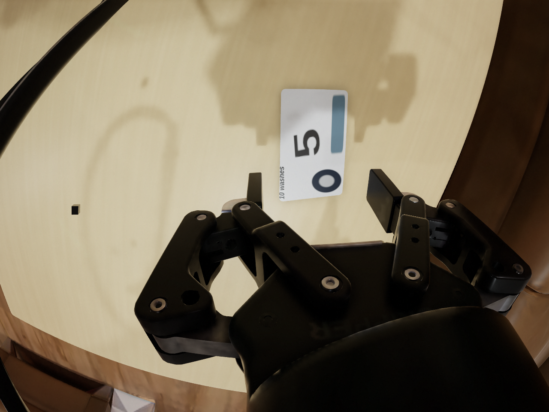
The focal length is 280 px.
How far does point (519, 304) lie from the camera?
1.090 ft

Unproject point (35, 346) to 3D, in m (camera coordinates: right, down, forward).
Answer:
(-1.286, 0.755, 0.994)

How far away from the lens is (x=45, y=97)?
0.17 m

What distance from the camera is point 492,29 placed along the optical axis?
0.16 metres

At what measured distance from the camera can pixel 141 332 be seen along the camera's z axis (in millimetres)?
284

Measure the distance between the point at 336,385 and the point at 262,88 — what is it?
7.38 inches

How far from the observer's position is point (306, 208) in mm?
227

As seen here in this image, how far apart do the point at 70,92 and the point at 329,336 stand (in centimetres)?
24.7

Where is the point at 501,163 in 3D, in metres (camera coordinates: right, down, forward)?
(0.458, -0.086, 0.437)

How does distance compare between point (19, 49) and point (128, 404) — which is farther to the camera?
point (128, 404)

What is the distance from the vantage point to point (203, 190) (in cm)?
21.7

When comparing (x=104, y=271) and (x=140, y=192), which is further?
(x=104, y=271)

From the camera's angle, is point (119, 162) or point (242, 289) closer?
point (119, 162)

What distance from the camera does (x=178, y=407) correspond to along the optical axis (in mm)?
1164

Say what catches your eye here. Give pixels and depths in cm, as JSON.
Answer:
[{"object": "white card", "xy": [313, 150], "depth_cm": 20.5}]

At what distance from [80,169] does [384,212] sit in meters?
0.24

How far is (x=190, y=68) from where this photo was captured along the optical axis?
178 mm

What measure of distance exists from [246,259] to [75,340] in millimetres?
360
